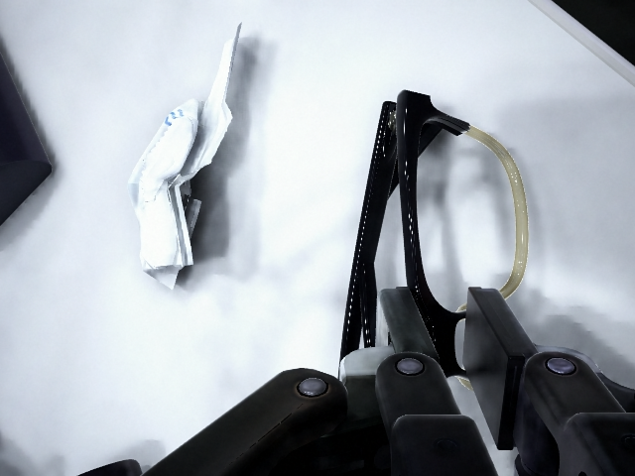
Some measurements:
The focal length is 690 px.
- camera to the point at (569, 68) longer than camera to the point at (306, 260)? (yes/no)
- no
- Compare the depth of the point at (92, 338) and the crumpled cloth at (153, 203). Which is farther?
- the point at (92, 338)
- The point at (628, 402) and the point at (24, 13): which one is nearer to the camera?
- the point at (628, 402)
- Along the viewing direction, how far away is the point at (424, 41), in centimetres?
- 21.8cm
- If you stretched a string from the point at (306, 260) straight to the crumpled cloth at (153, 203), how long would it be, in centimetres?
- 5.6cm
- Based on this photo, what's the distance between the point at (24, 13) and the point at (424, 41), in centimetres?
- 20.1cm
